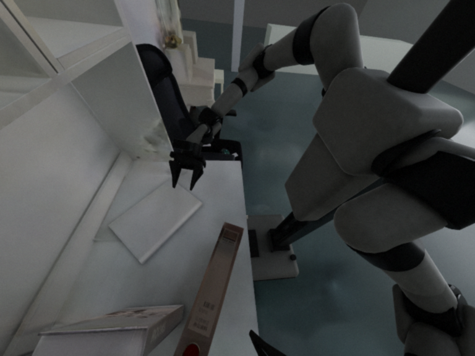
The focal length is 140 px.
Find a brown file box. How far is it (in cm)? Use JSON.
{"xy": [225, 247], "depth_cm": 35.2}
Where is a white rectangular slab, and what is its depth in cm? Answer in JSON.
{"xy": [138, 232], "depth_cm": 55.7}
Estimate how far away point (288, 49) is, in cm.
36.8
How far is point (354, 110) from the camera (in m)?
0.249
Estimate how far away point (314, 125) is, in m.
0.358
